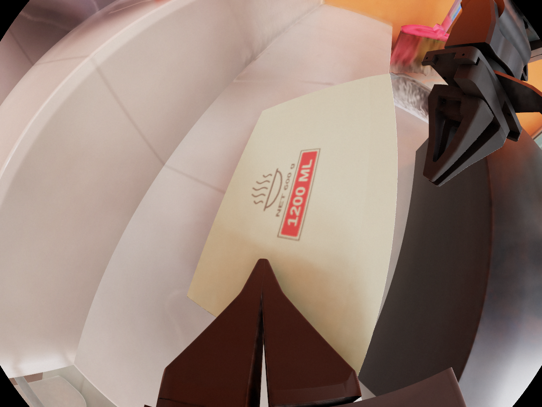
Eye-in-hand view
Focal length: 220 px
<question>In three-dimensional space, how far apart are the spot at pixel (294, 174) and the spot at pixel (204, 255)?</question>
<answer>3.3 inches</answer>
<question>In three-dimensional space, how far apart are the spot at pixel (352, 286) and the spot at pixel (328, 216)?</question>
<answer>1.5 inches</answer>
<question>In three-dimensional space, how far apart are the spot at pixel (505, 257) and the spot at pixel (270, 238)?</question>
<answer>10.1 inches</answer>
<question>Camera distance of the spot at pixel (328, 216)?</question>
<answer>4.2 inches</answer>
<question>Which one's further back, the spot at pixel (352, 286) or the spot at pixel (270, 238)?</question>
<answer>The spot at pixel (270, 238)</answer>
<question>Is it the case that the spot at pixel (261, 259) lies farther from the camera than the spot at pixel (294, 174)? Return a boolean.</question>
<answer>False</answer>
